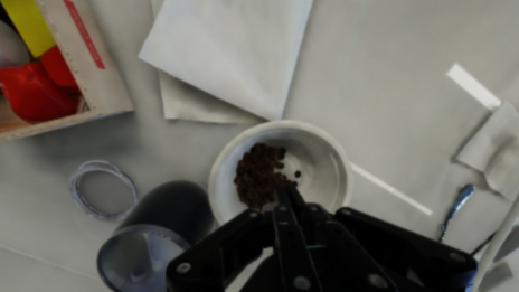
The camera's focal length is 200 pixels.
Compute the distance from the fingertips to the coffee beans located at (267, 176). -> Around 83 mm
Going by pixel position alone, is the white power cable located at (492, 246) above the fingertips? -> No
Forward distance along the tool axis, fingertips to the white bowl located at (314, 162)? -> Around 86 mm
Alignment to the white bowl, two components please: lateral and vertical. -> 54 mm right, 4 mm up
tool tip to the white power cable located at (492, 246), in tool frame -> 259 mm right, 87 mm down, 36 mm forward
